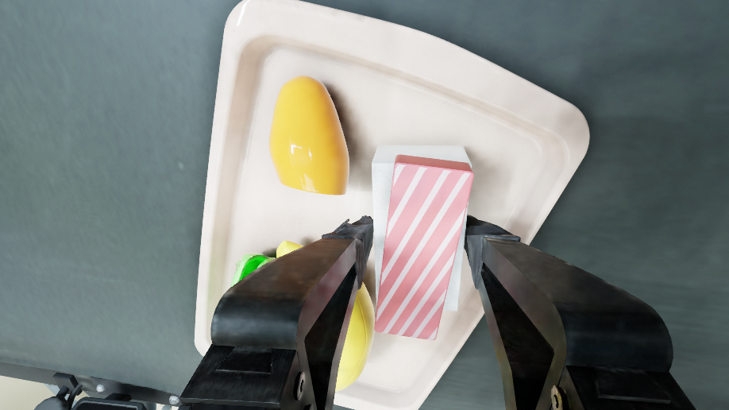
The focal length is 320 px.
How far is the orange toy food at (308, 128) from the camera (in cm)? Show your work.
Actual size ≈ 4.4 cm
Edge pixels: (308, 76), (308, 191)
Size in pixels = 191 - 76 = 115 px
Depth = focal length · actual size / size in pixels = 320 · 4.4 / 115 = 12.2 cm
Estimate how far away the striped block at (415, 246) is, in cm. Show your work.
Actual size ≈ 2.6 cm
Edge pixels: (384, 243), (456, 252)
Size in pixels = √((456 - 384)² + (252 - 243)²) = 73 px
Depth = focal length · actual size / size in pixels = 320 · 2.6 / 73 = 11.4 cm
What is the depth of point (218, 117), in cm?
13.4
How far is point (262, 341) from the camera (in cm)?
6.7
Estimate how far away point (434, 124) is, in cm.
13.7
